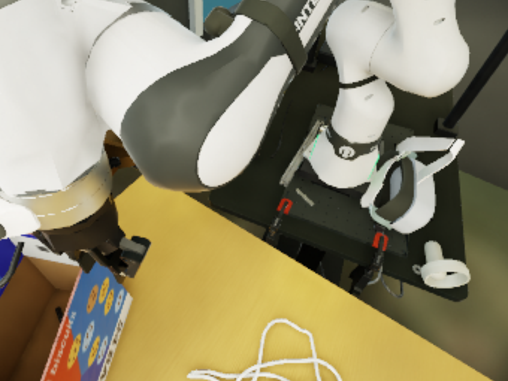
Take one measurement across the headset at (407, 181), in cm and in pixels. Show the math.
Physical size ~ 21.9 cm
Edges: (388, 230), (426, 137)
Size in the image = sqrt((426 - 388)**2 + (230 - 137)**2) = 100 px
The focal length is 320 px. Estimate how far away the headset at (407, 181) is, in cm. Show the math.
Distance = focal length * physical size / size in the image = 320 * 21.9 / 100 = 70.1 cm
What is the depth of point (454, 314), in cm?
163.4
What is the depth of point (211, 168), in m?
0.195
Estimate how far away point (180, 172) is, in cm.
19.1
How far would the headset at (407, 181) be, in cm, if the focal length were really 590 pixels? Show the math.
Distance = focal length * physical size / size in the image = 590 * 21.9 / 100 = 129.2 cm
